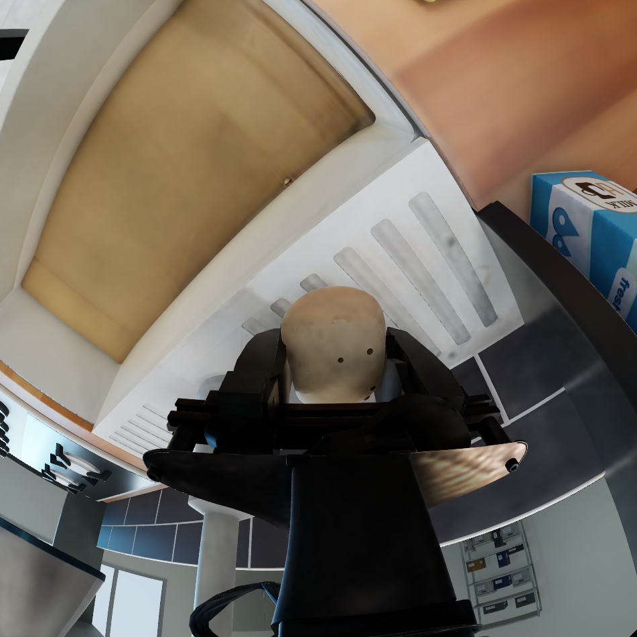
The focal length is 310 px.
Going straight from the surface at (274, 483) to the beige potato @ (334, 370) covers 1.7in.
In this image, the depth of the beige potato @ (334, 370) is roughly 4.0in.
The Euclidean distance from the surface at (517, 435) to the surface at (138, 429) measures 10.5in.
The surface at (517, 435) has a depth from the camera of 5.0in.
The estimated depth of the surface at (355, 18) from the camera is 2.6in.
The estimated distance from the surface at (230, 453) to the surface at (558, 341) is 4.6in.
